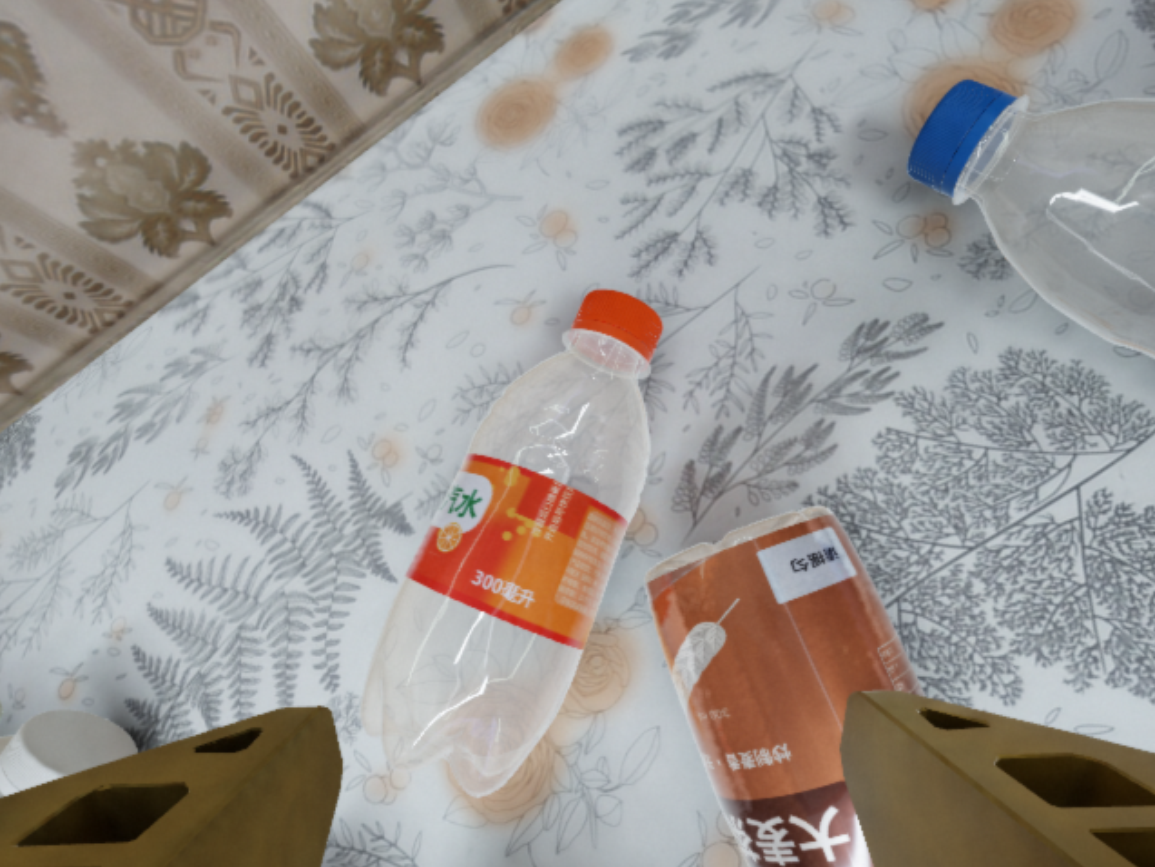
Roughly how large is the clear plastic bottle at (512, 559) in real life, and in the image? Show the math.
Real size ≈ 13.6 cm
Edge pixels: (435, 761), (604, 323)
Apparent size = √((604 − 435)² + (761 − 323)²) = 469 px
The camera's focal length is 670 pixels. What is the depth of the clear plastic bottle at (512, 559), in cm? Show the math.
Distance = focal length × real size / apparent size = 670 × 13.6 / 469 = 19.4 cm
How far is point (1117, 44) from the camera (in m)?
0.234
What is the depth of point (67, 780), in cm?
6.8
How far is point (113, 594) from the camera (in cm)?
29.4
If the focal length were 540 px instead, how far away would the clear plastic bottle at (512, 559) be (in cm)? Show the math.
Distance = focal length × real size / apparent size = 540 × 13.6 / 469 = 15.7 cm
